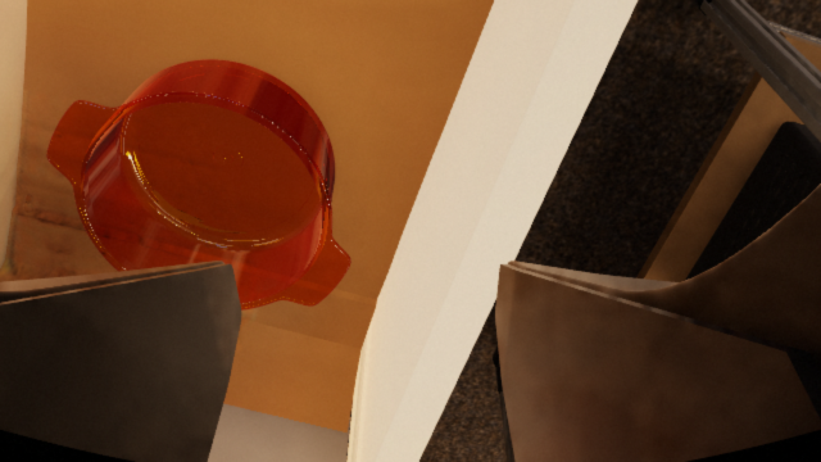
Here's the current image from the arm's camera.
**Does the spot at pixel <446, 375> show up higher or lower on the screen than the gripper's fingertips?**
lower

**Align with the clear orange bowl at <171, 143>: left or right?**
left

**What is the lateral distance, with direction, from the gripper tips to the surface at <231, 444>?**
5.9 cm to the left

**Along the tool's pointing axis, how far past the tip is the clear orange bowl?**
about 15.8 cm

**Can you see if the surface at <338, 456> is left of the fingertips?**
yes

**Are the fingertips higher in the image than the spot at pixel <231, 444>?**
yes

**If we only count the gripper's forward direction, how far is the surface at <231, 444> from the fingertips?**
about 8.4 cm

